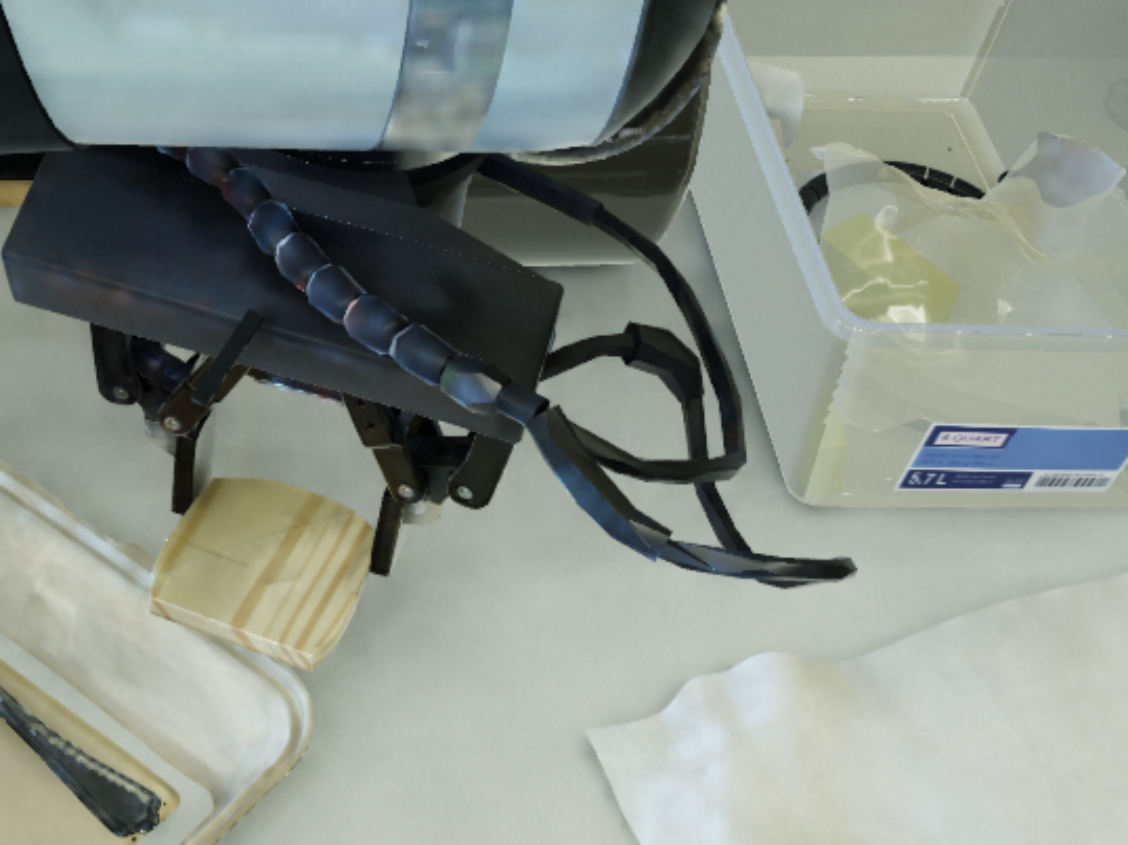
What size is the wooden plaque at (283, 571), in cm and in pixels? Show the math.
True size: about 6.5 cm
Endpoints: (172, 531), (358, 599)
Size in pixels = sqrt((358 - 172)^2 + (599 - 531)^2) = 198 px
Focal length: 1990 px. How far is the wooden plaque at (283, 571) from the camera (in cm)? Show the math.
Distance from the camera = focal length * true size / size in pixels = 1990 * 6.5 / 198 = 65.3 cm
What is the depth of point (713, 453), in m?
0.812
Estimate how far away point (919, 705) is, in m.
0.720
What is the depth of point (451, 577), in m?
0.756
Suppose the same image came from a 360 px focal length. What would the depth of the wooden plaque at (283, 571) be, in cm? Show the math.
Distance from the camera = focal length * true size / size in pixels = 360 * 6.5 / 198 = 11.8 cm
